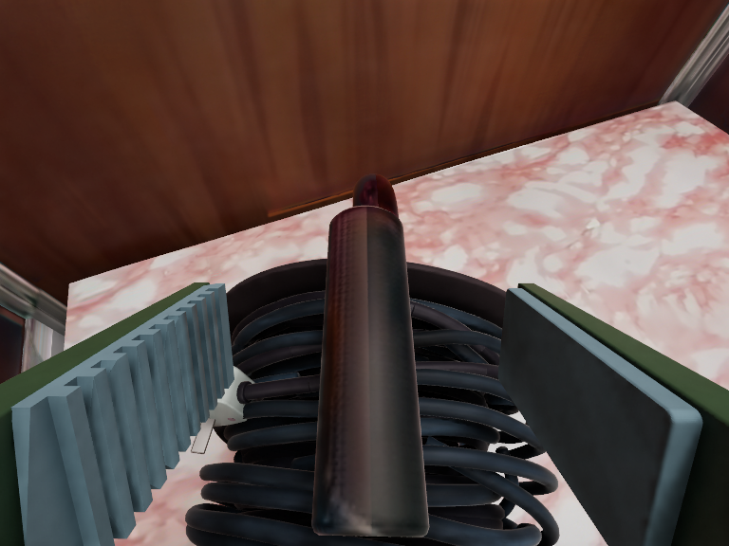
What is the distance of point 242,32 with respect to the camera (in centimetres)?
36.7

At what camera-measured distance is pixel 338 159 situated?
1.785 feet

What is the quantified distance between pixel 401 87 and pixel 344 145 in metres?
0.110

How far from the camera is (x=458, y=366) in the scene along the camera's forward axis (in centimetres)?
16.8

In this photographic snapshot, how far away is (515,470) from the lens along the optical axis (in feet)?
0.494

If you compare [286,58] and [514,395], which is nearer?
[514,395]

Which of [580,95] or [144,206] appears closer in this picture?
[144,206]

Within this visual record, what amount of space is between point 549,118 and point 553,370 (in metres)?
0.740

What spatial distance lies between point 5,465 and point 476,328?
6.94 inches

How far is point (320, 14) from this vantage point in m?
0.384

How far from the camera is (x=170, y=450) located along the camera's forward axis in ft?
0.193

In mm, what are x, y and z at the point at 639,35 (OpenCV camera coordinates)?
(451, -390, 594)

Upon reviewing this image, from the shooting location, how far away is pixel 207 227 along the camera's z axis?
544 millimetres

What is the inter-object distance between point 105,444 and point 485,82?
0.624 meters

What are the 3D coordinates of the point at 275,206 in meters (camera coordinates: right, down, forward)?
(-0.138, -0.104, 0.565)

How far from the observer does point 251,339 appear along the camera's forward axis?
209 mm

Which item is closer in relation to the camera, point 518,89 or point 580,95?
point 518,89
